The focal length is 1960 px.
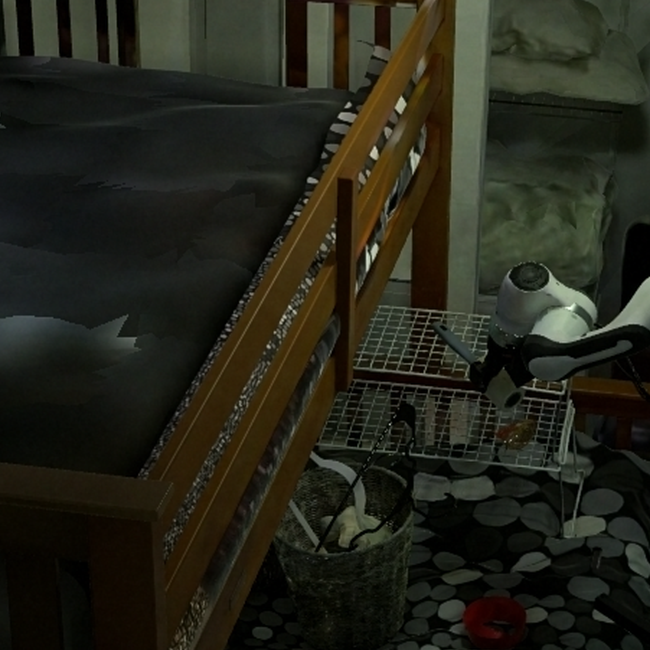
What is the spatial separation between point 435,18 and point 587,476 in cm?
105.2

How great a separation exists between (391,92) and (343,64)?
2.132 ft

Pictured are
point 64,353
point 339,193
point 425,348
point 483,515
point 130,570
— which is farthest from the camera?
point 425,348

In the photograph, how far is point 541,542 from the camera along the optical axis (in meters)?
3.95

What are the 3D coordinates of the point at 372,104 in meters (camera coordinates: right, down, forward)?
(0.080, -0.369, 3.278)

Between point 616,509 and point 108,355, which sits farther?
point 616,509

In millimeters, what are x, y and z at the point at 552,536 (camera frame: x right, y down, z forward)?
(464, 431, 4008)

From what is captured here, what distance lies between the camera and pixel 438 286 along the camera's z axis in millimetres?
4213

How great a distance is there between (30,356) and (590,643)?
1.41 m

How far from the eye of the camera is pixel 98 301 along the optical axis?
287.7cm

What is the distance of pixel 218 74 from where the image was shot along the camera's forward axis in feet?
16.34

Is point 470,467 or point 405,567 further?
point 470,467

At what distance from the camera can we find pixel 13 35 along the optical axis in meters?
4.64

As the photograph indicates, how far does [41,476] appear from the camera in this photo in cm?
216.4

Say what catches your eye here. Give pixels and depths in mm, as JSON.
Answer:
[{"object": "black hanger", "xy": [407, 415], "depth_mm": 3746}, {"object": "red bowl", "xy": [492, 642], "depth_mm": 3623}]

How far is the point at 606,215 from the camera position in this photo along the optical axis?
5.28 m

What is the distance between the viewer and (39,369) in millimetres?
2724

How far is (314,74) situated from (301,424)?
2.13 m
